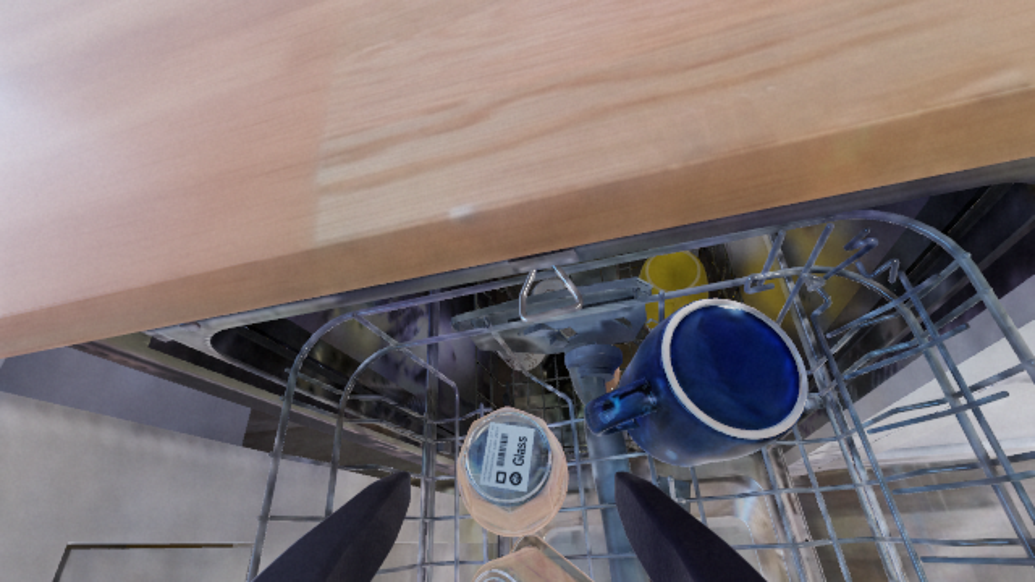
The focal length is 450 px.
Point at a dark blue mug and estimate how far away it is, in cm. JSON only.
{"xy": [686, 387], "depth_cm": 24.9}
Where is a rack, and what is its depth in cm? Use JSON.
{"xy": [510, 400], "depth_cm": 74.0}
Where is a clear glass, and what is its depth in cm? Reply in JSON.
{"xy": [519, 469], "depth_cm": 24.3}
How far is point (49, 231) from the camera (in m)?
0.185
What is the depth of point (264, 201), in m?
0.155
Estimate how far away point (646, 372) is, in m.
0.269
